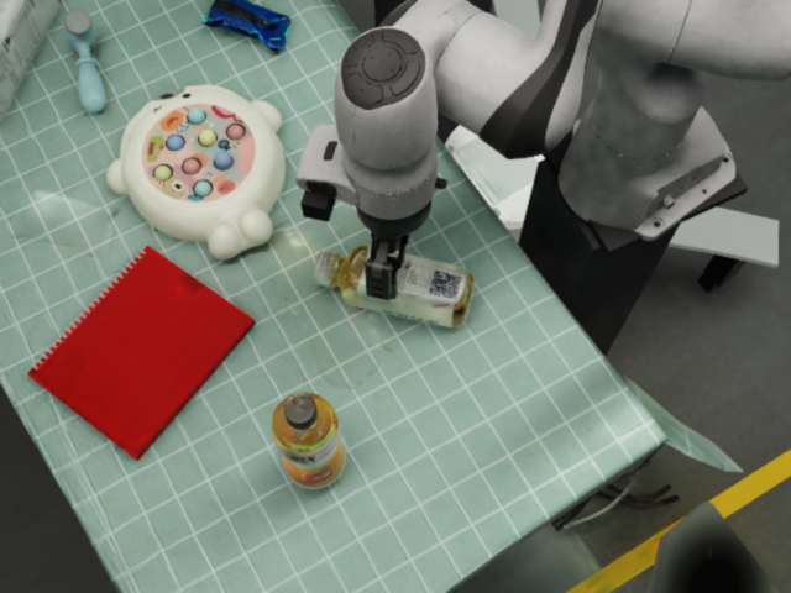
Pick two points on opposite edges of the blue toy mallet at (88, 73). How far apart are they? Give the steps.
Actual span: about 13.1 cm
Endpoints: (75, 10), (97, 111)
Span in pixels = sqrt((97 - 75)^2 + (111 - 10)^2) = 103 px
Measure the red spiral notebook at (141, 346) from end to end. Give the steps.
Actual span: about 20.8 cm
Endpoints: (81, 417), (198, 280)
Span in pixels = sqrt((198 - 81)^2 + (417 - 280)^2) = 180 px
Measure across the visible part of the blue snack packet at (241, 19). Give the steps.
Actual span: about 11.1 cm
Endpoints: (210, 8), (287, 35)
Span in pixels = sqrt((287 - 210)^2 + (35 - 8)^2) = 82 px
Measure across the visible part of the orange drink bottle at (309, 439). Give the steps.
Actual span: about 6.3 cm
Endpoints: (278, 450), (339, 430)
Span in pixels = sqrt((339 - 278)^2 + (450 - 430)^2) = 64 px
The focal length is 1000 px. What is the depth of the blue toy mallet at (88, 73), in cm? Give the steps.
Depth = focal length * actual span / span in pixels = 1000 * 13.1 / 103 = 127.2 cm
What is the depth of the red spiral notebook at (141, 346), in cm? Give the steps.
Depth = focal length * actual span / span in pixels = 1000 * 20.8 / 180 = 115.6 cm
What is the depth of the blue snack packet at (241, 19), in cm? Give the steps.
Depth = focal length * actual span / span in pixels = 1000 * 11.1 / 82 = 135.4 cm
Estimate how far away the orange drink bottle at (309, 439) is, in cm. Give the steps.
Depth = focal length * actual span / span in pixels = 1000 * 6.3 / 64 = 98.4 cm
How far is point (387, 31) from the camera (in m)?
0.806
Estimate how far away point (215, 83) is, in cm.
133.0
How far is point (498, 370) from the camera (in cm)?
116.9
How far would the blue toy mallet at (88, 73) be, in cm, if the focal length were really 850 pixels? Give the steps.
Depth = focal length * actual span / span in pixels = 850 * 13.1 / 103 = 108.1 cm
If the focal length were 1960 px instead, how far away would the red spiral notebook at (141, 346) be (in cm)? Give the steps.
Depth = focal length * actual span / span in pixels = 1960 * 20.8 / 180 = 226.5 cm
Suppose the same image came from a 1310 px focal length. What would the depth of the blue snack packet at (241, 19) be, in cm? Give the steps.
Depth = focal length * actual span / span in pixels = 1310 * 11.1 / 82 = 177.3 cm
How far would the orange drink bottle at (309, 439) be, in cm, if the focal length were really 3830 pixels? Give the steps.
Depth = focal length * actual span / span in pixels = 3830 * 6.3 / 64 = 377.0 cm
